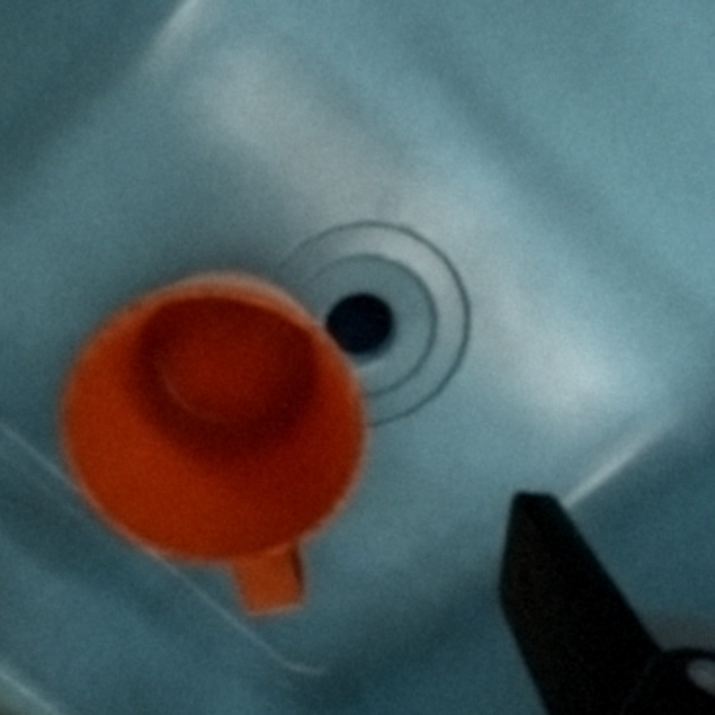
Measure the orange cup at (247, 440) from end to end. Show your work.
True span: about 5.5 cm
Opposite edges: (89, 341), (342, 500)
Span in the image = sqrt((342 - 89)^2 + (500 - 341)^2) = 299 px
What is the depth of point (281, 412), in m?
0.179
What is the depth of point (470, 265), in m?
0.169
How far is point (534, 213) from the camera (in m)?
0.163
